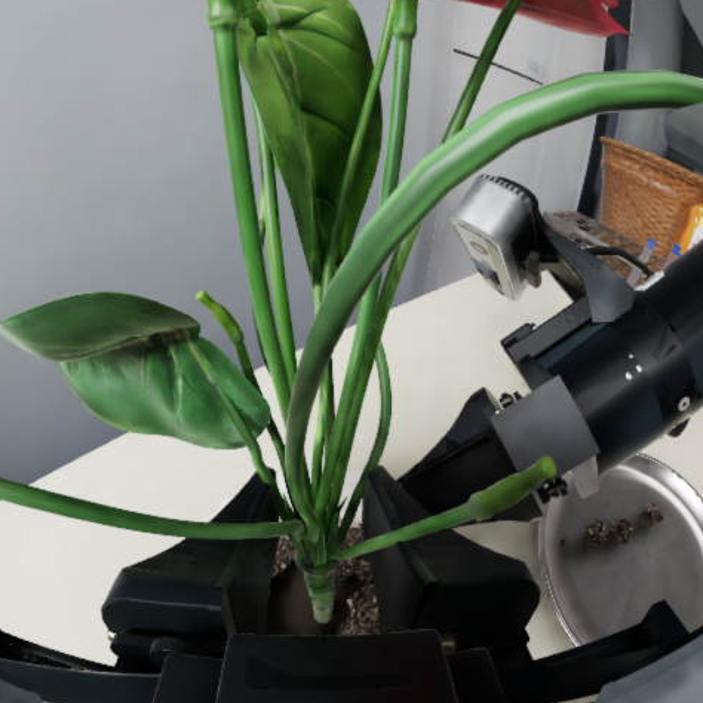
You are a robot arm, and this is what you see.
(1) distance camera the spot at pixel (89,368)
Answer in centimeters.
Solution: 10.5 centimetres
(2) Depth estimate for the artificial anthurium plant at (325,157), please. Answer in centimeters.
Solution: 9.9 centimetres
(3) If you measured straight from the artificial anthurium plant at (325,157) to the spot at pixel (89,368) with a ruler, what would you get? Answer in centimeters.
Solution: 9.7 centimetres
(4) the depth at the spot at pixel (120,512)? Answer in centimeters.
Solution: 4.6 centimetres
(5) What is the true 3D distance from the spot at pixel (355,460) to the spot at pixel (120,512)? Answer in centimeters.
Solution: 25.2 centimetres
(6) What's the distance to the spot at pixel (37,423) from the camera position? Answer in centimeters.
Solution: 51.0 centimetres
